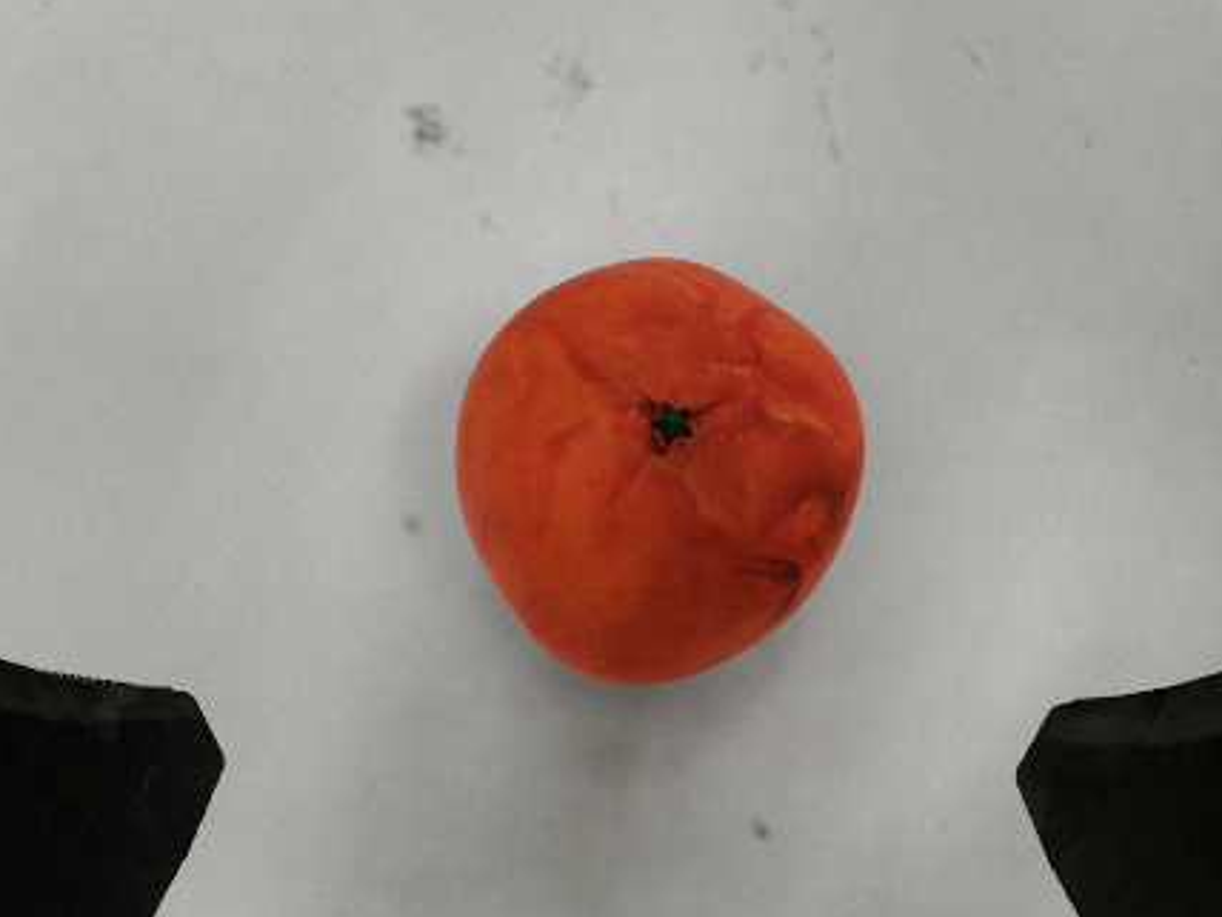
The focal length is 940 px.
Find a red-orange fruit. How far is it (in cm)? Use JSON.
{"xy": [615, 512], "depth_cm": 12.1}
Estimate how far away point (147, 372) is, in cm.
19.3
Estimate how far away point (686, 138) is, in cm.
19.7
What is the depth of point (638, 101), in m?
0.198
